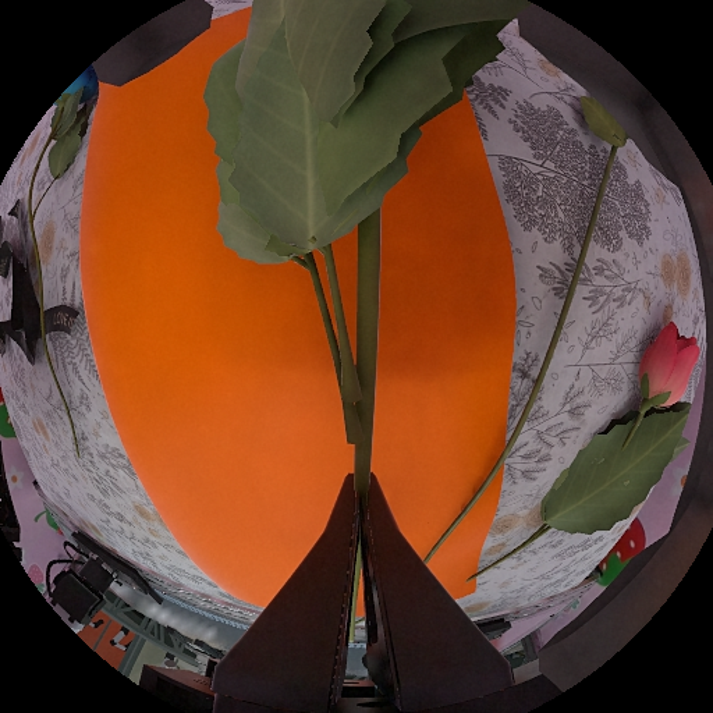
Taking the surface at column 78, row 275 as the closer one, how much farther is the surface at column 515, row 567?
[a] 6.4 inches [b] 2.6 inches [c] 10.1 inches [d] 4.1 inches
b
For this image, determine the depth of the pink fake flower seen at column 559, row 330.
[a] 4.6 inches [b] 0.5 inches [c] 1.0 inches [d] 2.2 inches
a
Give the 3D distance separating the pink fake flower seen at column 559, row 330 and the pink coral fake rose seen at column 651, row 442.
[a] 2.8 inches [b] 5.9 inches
b
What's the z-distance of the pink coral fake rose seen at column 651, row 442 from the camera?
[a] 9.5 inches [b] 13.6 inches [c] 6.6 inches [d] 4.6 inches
d
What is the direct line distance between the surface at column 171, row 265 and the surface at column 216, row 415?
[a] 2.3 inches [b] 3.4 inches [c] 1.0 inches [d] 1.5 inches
b
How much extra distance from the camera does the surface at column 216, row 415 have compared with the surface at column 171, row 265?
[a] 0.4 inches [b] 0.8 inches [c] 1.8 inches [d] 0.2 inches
b
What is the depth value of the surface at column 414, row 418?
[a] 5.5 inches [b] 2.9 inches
a
